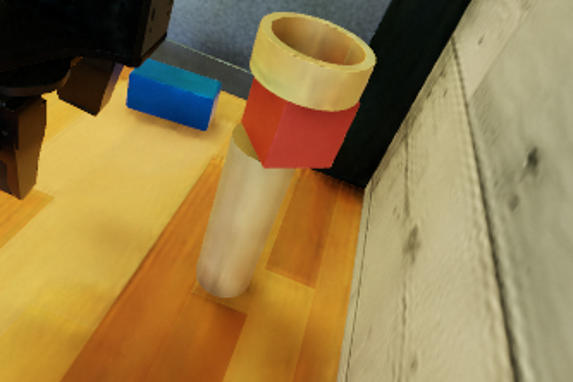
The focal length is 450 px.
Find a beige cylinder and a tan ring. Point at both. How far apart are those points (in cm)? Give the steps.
Beige cylinder: at (224, 241), depth ≈ 19.9 cm
Tan ring: at (284, 54), depth ≈ 13.6 cm
Gap across the image ≈ 6.9 cm
Depth gap = 19.9 - 13.6 = 6.3 cm
Total distance = √(gap across the image² + depth gap²) = √(6.9² + 6.3²) = 9.3 cm
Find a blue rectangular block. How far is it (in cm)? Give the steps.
Position in the image: (188, 104)
Opposite edges: (129, 80), (216, 107)
Size in the image = √((216 - 129)² + (107 - 80)²) = 91 px
Real size ≈ 6.1 cm
Depth = focal length · real size / size in the image = 450 · 6.1 / 91 = 30.2 cm
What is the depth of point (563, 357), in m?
0.08
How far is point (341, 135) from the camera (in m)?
0.17
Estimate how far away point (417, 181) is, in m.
0.21
